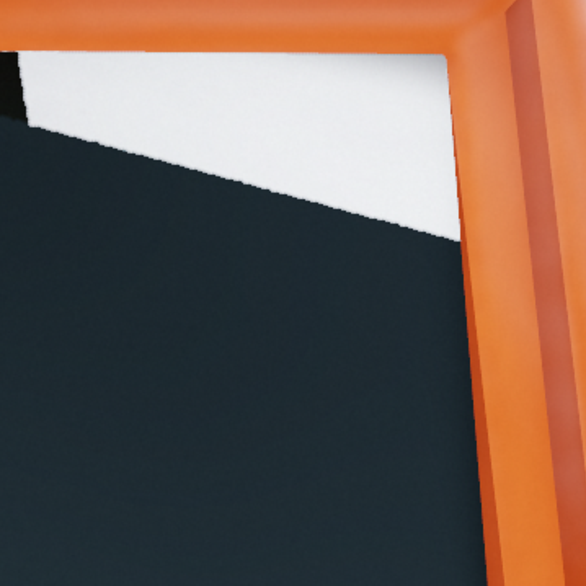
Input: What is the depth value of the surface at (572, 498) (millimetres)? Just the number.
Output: 111
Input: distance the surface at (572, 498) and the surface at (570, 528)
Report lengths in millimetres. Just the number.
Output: 2
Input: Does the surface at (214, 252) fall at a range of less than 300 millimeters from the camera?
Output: yes
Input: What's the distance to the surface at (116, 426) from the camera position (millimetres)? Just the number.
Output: 113
